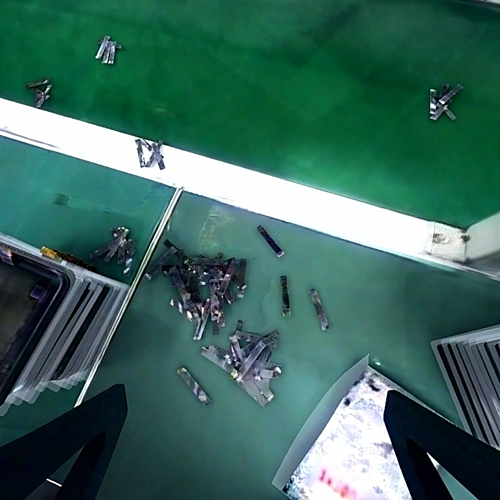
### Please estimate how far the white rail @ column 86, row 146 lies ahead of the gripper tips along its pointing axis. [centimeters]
27.9 cm

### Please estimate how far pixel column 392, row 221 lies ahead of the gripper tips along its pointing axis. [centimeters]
22.7 cm

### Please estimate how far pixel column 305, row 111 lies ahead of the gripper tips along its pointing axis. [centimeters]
31.7 cm

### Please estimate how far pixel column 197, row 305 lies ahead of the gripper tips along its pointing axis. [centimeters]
17.1 cm

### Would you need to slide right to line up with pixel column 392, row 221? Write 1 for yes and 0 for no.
1

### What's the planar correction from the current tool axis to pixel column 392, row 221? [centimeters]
right: 16.2 cm, up: 3.6 cm

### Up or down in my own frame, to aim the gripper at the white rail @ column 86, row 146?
up

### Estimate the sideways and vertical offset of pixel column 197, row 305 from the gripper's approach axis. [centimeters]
left: 6.1 cm, down: 4.7 cm

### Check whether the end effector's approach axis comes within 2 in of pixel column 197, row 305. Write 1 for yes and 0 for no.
0

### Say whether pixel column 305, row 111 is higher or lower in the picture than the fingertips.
higher

